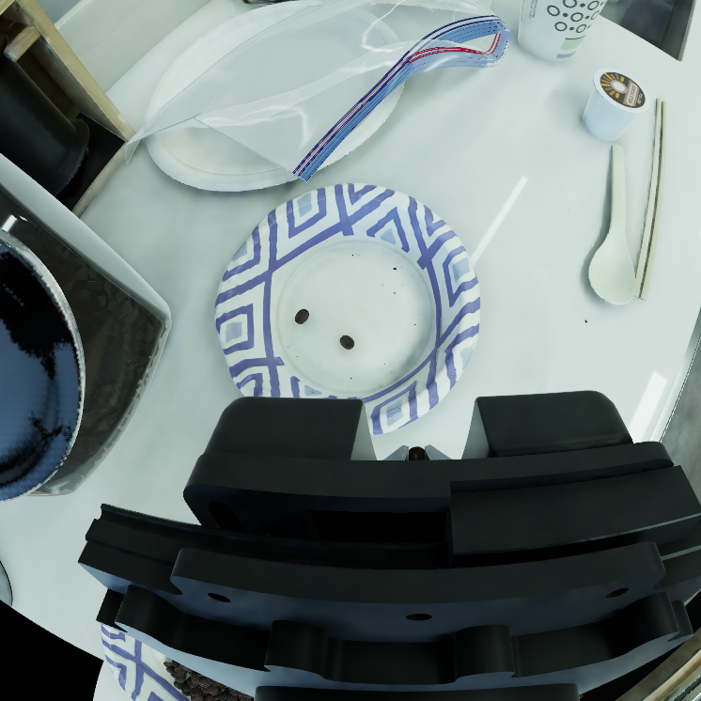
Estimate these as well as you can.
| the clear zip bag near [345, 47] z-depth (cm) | 20 |
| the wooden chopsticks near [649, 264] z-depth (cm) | 24 |
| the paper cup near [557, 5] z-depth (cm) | 21 |
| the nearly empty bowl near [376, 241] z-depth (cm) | 26 |
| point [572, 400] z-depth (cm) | 5 |
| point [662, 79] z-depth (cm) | 26 |
